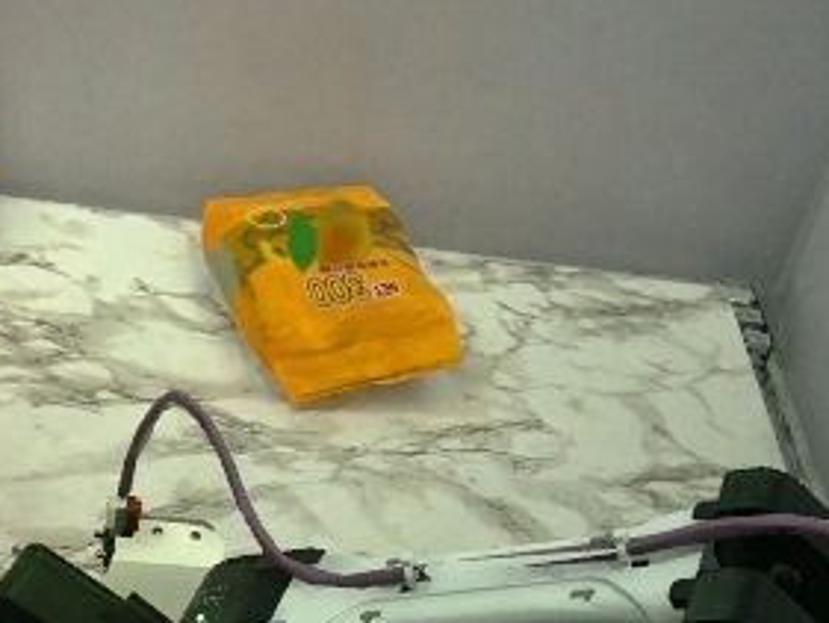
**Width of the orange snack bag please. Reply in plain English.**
Best guess: 0.5 ft.

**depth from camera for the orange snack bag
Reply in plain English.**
Its depth is about 5.0 ft.

